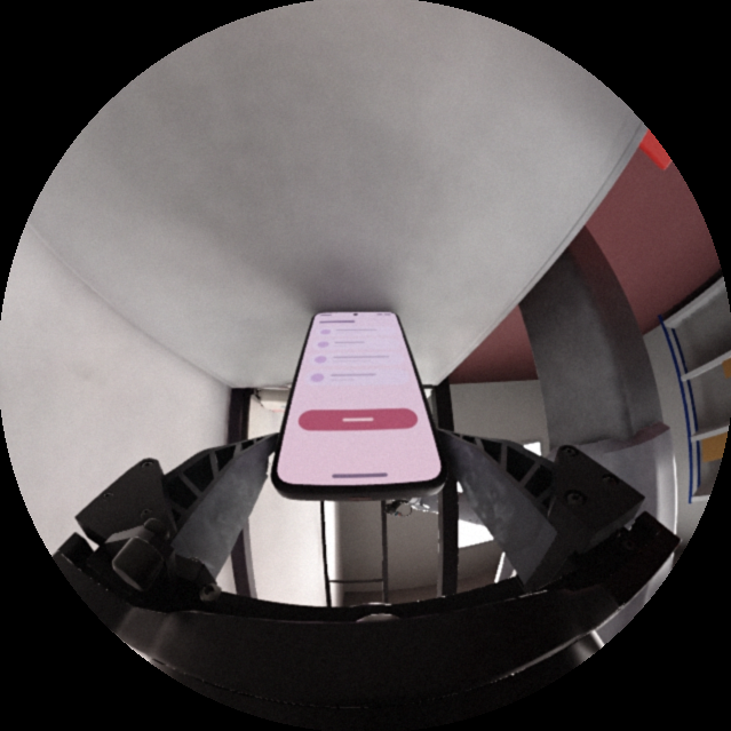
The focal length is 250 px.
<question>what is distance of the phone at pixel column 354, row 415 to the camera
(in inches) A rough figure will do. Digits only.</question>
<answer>5</answer>
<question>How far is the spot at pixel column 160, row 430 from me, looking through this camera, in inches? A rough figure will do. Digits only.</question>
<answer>9</answer>
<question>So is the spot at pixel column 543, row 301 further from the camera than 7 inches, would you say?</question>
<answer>Yes</answer>
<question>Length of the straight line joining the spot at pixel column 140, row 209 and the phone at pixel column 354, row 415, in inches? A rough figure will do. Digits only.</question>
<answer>7</answer>
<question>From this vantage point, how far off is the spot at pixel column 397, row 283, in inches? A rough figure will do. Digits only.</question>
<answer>7</answer>
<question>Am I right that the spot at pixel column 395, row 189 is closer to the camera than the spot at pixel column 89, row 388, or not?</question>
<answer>Yes</answer>
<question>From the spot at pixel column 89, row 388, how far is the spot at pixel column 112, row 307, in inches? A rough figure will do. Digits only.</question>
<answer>3</answer>
